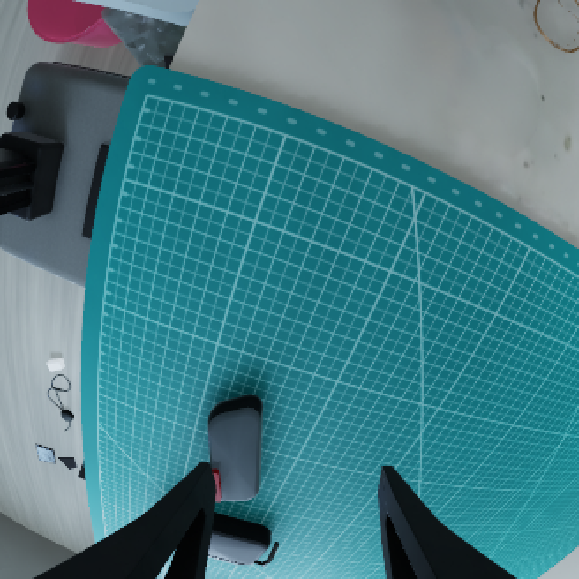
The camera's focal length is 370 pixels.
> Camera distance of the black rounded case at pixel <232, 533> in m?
That's 0.175 metres.
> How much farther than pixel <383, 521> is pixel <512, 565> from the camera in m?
I'd say 0.135 metres.
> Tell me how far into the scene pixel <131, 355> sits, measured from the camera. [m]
Around 0.145 metres.
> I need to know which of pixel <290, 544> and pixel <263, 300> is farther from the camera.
My answer is pixel <290, 544>.
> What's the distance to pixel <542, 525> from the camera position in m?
Maybe 0.199 metres.
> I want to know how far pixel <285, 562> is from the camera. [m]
0.209 metres or so.
